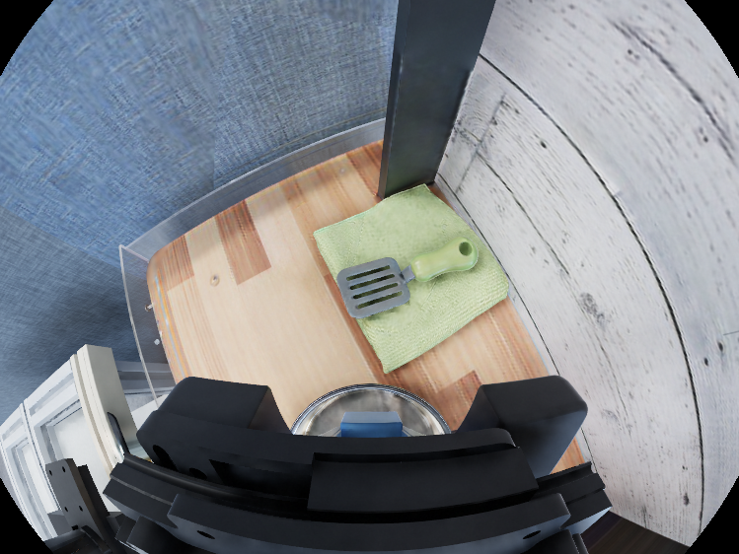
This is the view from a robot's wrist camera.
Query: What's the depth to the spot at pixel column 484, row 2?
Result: 7.4 cm
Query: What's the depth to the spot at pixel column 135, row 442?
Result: 18.6 cm
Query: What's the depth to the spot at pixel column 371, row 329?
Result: 17.9 cm
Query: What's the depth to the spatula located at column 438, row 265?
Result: 17.6 cm
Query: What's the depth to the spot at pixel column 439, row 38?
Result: 8.7 cm
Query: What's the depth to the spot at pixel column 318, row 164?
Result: 22.5 cm
